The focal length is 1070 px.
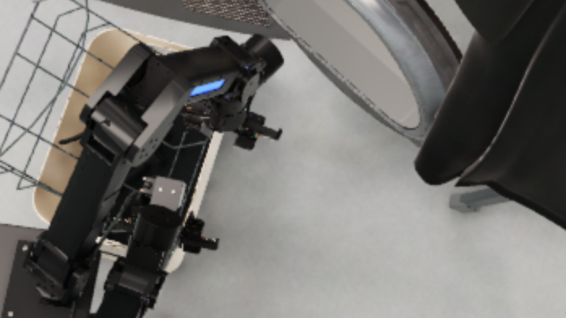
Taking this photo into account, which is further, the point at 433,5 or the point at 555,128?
the point at 433,5

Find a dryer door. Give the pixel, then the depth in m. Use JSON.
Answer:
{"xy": [401, 44], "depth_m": 1.442}

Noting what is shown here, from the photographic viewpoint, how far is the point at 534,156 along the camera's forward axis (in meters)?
1.400

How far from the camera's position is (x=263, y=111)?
2.059 meters

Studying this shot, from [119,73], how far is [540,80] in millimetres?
486

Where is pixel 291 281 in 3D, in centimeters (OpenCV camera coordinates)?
(1.5, 22.4, 195.5)

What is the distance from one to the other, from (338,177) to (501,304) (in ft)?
1.261

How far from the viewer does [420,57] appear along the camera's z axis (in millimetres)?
1454

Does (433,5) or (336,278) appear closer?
(336,278)

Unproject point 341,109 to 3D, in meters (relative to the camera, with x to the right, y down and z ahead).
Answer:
(0.113, -0.095, 2.066)

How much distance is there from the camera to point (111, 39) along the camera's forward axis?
1.877m

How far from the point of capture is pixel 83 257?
142.2 centimetres

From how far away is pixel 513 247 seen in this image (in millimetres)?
1989

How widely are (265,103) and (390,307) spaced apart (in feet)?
1.506

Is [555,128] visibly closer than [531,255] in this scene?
Yes

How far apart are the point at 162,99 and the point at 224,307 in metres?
0.774

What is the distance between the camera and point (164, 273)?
1534 millimetres

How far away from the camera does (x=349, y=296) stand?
1949mm
